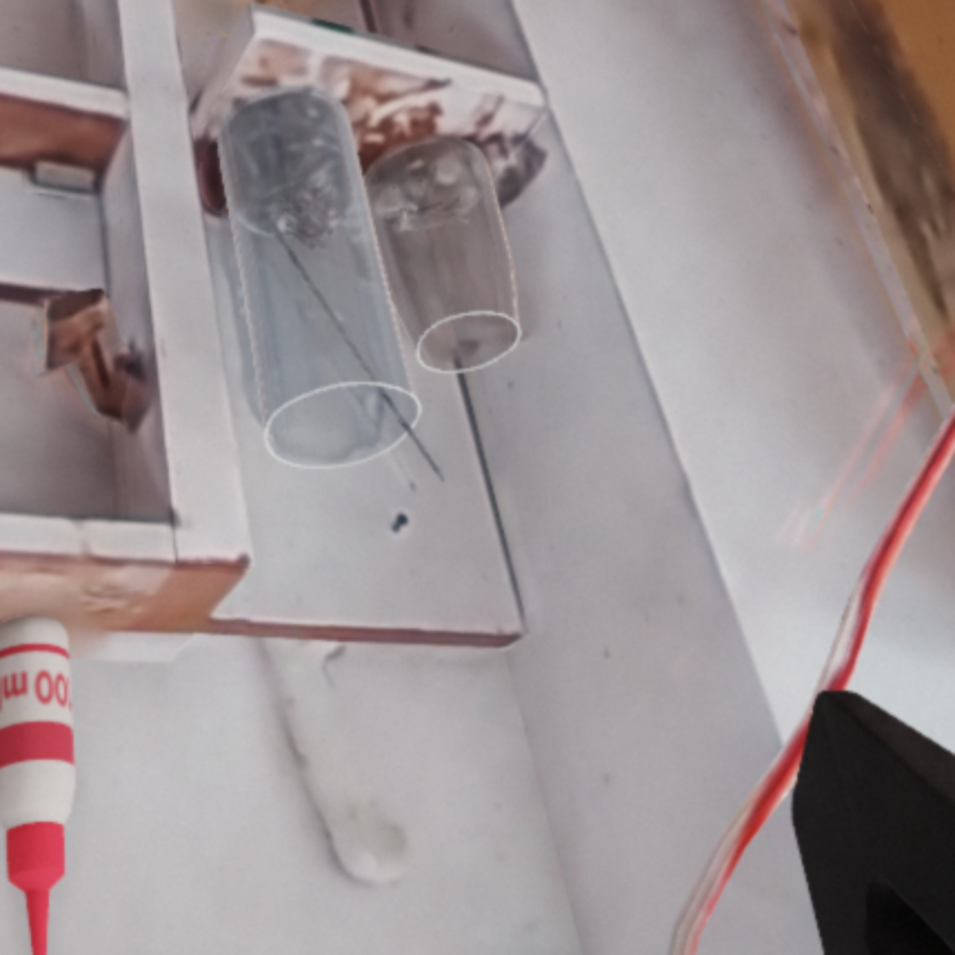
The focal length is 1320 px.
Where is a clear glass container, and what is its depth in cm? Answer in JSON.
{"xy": [300, 207], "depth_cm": 70.3}
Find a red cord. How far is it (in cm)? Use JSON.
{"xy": [913, 503], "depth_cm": 53.8}
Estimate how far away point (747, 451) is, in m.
0.69
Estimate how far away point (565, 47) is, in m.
0.85
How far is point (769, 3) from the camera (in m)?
1.17
